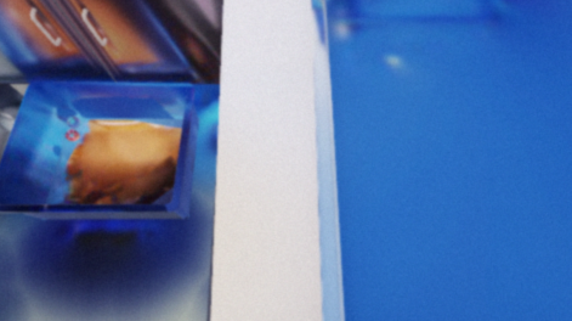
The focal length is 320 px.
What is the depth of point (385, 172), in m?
0.24
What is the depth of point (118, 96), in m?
0.92
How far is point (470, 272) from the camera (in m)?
0.21
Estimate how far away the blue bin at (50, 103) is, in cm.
86.2
